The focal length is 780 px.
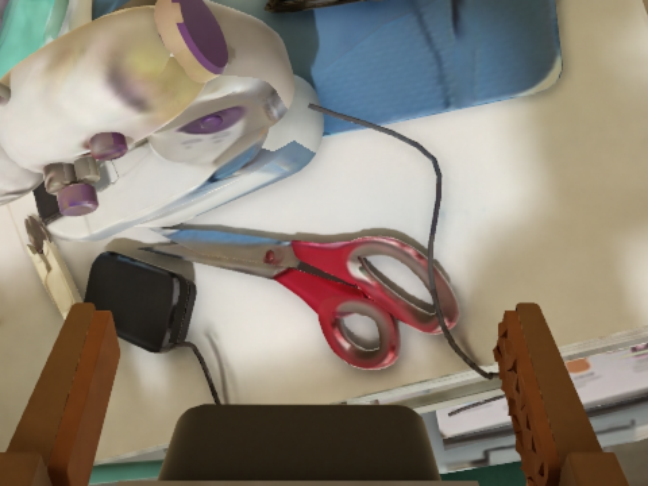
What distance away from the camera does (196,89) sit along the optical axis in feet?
1.333

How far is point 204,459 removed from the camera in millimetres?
65

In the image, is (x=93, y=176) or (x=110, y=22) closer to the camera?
(x=110, y=22)

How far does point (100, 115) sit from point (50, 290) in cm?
27.2

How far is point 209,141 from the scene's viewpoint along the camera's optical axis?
0.491 metres

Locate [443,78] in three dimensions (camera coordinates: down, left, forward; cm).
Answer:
(-10.8, -7.9, 51.9)

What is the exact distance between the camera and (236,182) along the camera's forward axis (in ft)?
1.785

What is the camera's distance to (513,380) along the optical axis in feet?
0.454

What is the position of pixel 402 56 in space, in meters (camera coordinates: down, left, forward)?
(-0.127, -0.054, 0.534)

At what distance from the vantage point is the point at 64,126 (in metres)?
0.399

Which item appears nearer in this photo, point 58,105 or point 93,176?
point 58,105

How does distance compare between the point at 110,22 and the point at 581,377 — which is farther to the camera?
the point at 581,377

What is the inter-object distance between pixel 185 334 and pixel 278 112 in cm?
18.8

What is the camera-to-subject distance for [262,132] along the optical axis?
48.3 cm

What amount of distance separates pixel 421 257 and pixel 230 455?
438 millimetres

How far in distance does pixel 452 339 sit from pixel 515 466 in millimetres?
592

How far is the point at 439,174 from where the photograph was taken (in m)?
0.504
